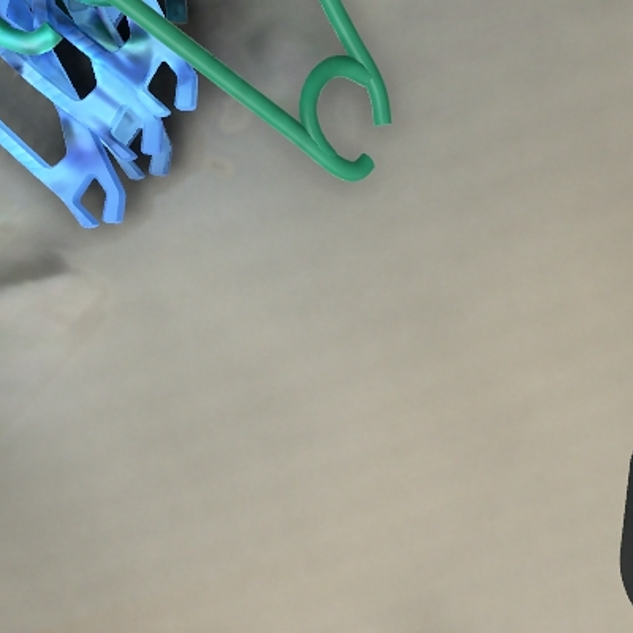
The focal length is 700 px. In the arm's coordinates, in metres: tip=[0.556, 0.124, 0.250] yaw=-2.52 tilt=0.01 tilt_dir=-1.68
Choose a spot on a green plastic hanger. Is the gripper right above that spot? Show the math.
Green plastic hanger: pixel (141, 15)
Spot straight below the gripper: (261, 273)
Error right in the image ≈ -0.042 m
Error up in the image ≈ 0.096 m
Image right, in the arm's axes = (cos(yaw), sin(yaw)) = (cos(-2.52), sin(-2.52)) = (-0.813, -0.582)
Image up, in the arm's axes = (-sin(yaw), cos(yaw)) = (0.582, -0.813)
Move = error right × image right + error up × image up = -0.042 × (-0.813, -0.582) + 0.096 × (0.582, -0.813) = (0.090, -0.054) m
Target = tip + move = (0.556, 0.124) + (0.090, -0.054) = (0.646, 0.070) m
Length of the move = √(0.090² + (-0.054)²) = 0.105 m
Lined up (within 0.02 m)? 0.105 ≥ 0.02, so no
